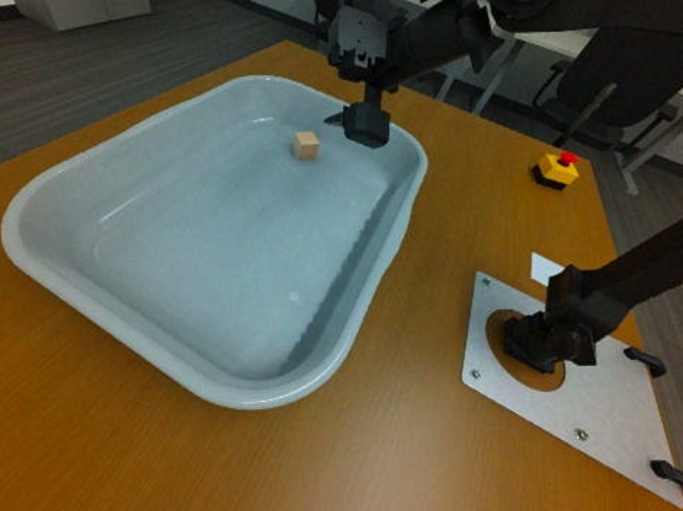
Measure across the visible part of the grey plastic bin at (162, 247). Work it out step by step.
Actual size: about 47.0 cm
Edges: (81, 152), (371, 297)
Apparent size = sqrt((371 - 81)^2 + (297 - 152)^2) = 324 px
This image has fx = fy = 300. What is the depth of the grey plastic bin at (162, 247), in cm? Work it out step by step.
Depth = focal length * actual size / apparent size = 300 * 47.0 / 324 = 43.5 cm
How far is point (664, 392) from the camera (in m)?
1.285
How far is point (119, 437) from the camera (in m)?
0.322
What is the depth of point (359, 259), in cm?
51.2
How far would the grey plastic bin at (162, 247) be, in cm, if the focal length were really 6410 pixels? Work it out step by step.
Depth = focal length * actual size / apparent size = 6410 * 47.0 / 324 = 929.8 cm
